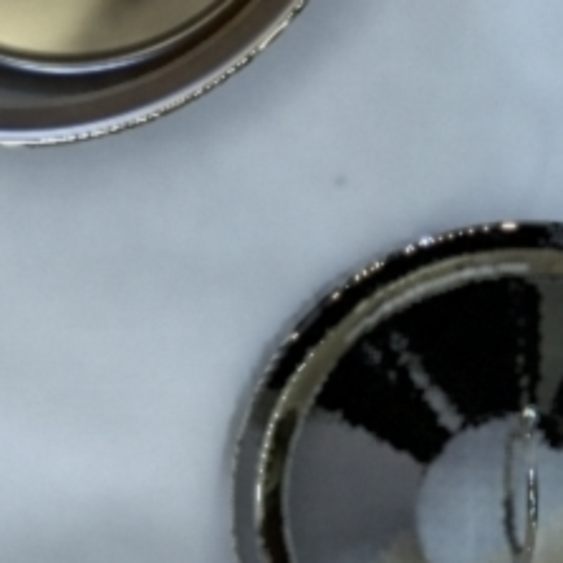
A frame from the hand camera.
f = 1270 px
dist the point at (506, 172) to the point at (362, 402) (millimeters):
45
estimated 3D distance, the point at (16, 117) to the point at (518, 18) (millimeters):
82
more remote of the point at (16, 117) and the point at (518, 18):
point at (518, 18)
the point at (231, 551) camera distance (millimeters):
222
the point at (503, 455) distance from lens (millimeters):
213
